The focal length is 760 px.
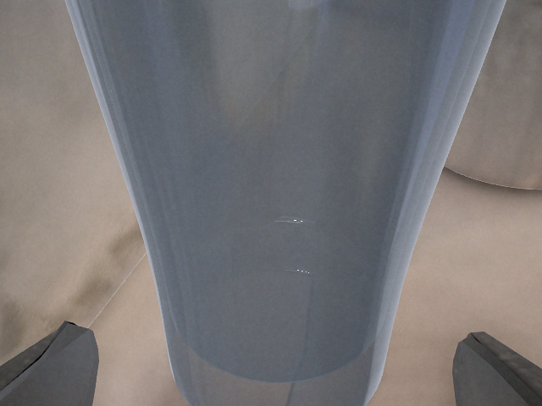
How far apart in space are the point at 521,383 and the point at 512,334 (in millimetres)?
86

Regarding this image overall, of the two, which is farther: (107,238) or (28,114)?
(107,238)

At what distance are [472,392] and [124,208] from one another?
102 millimetres

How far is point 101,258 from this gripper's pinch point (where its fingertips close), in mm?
68

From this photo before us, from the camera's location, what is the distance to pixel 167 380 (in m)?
0.180

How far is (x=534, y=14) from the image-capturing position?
188 millimetres

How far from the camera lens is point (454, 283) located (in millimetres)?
204

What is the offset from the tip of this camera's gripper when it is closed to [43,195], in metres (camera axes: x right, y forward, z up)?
(-0.048, 0.020, 0.024)

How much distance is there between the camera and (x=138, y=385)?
0.179m

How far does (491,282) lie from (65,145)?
11.6cm

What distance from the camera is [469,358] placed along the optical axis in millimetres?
135

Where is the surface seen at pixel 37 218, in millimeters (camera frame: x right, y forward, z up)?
(-49, 161, -3)

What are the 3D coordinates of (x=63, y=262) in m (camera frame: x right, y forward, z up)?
(-0.048, 0.176, -0.014)

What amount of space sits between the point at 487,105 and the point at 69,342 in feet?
0.443

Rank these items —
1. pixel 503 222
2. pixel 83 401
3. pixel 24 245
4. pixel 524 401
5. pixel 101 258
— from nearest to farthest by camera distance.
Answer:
pixel 524 401, pixel 83 401, pixel 24 245, pixel 101 258, pixel 503 222

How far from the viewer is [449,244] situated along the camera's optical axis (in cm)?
21.5

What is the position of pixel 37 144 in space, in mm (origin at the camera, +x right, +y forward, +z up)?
(-47, 153, 12)

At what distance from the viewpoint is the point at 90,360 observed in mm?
143

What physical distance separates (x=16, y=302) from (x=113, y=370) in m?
0.032

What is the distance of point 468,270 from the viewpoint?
0.683ft

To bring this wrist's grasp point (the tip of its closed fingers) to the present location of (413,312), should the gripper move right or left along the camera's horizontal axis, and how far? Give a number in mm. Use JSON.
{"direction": "right", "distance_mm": 37}

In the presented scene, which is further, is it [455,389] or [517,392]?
[455,389]

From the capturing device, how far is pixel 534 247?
214 mm

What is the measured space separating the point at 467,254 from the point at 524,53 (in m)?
0.056

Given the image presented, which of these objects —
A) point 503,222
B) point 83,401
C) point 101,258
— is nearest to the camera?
point 83,401

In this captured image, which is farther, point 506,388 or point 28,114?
point 28,114

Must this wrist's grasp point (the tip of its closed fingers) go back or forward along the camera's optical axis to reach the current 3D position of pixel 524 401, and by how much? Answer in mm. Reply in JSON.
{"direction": "back", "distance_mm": 36}
